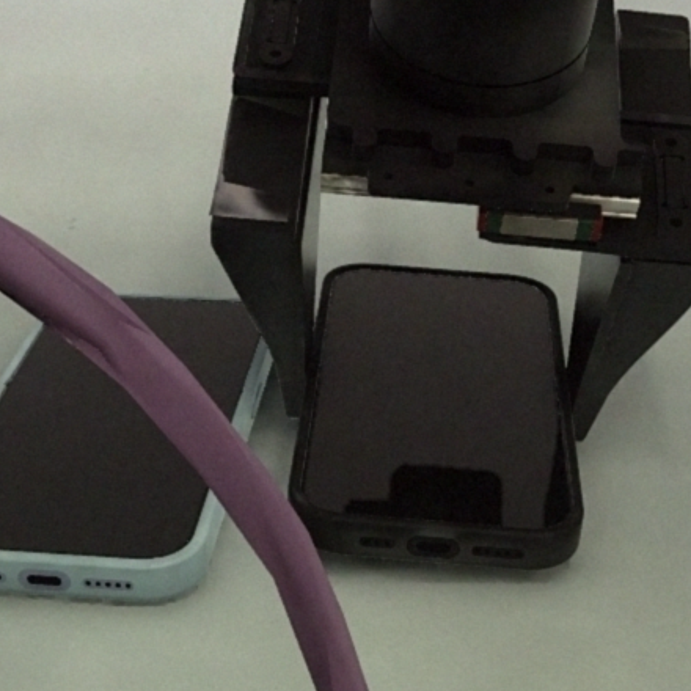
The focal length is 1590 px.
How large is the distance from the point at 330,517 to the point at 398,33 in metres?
0.121

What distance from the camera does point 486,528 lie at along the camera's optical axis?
39.3 cm

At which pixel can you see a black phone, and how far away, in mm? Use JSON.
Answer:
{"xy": [448, 426], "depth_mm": 438}

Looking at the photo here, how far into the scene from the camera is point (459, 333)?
48.7 cm

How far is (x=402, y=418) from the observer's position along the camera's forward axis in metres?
0.440

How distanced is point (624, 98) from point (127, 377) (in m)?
0.278

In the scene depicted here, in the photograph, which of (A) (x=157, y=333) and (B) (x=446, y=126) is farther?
(A) (x=157, y=333)

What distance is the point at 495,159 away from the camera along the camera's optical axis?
0.400 m

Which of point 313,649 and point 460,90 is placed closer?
point 313,649

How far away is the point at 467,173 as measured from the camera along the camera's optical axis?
1.300ft

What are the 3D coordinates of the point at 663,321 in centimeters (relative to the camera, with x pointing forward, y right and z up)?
(41.9, 8.4, 0.6)

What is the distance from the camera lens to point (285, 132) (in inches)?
16.93

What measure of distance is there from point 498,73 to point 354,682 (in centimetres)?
23.9

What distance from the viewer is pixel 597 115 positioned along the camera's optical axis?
0.404 metres

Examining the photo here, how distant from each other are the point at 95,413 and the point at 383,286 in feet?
0.364

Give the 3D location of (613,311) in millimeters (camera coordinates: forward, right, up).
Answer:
(418, 70, 9)

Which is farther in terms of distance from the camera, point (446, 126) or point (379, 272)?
point (379, 272)

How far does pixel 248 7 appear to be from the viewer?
1.491 ft
